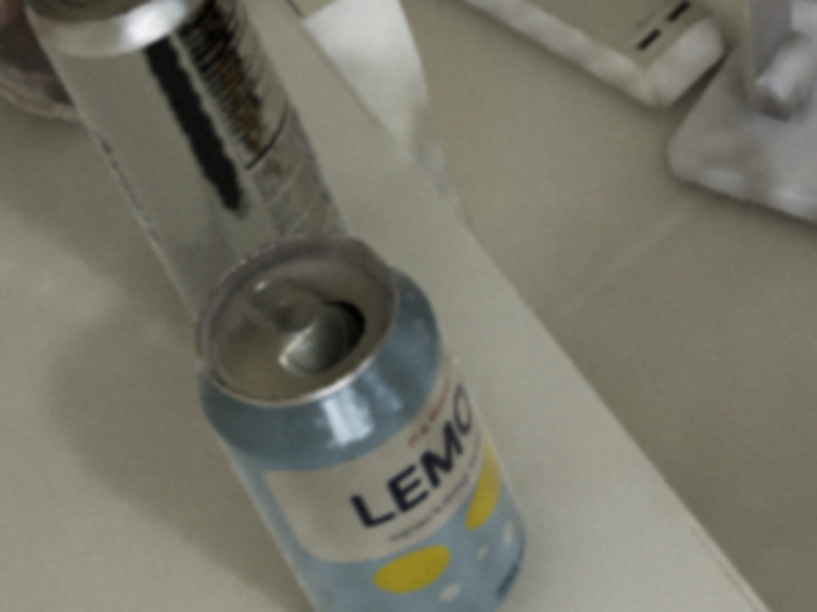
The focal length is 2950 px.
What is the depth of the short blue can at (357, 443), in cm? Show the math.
Actual size ≈ 6.4 cm
Edges: (249, 498), (467, 389)
Size in the image = √((467 - 249)² + (498 - 389)²) = 244 px
Distance from the camera = focal length · actual size / size in the image = 2950 · 6.4 / 244 = 77.4 cm
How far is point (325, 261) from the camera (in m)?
0.767
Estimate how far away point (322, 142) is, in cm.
95.9
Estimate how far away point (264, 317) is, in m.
0.757
